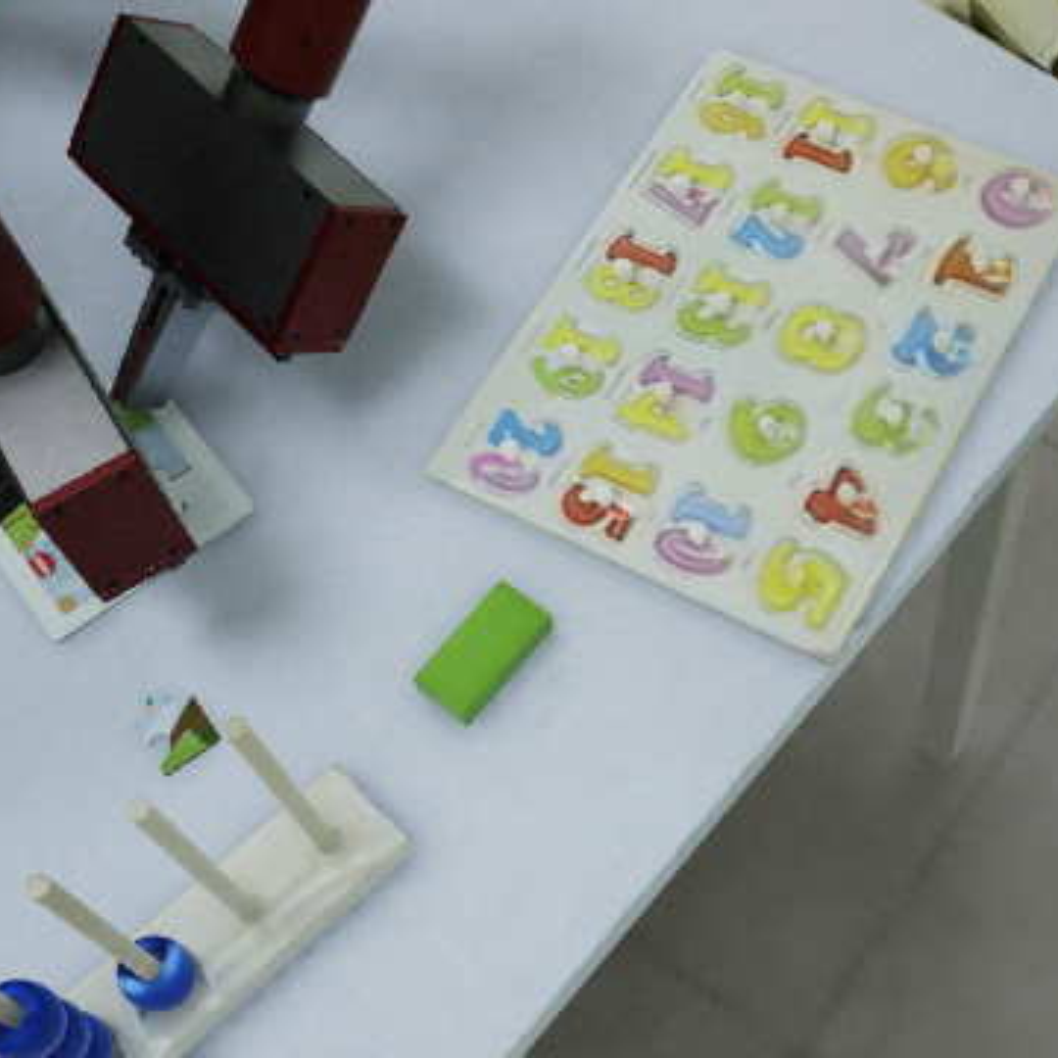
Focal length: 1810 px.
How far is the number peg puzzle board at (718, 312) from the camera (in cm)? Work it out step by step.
True size ≈ 21.5 cm
Opposite edges: (582, 238), (957, 442)
Size in the image = sqrt((957 - 582)^2 + (442 - 238)^2) = 427 px
Distance = focal length * true size / size in the image = 1810 * 21.5 / 427 = 91.1 cm
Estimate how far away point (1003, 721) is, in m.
1.568
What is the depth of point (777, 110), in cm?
93.3
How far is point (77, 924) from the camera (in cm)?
63.2
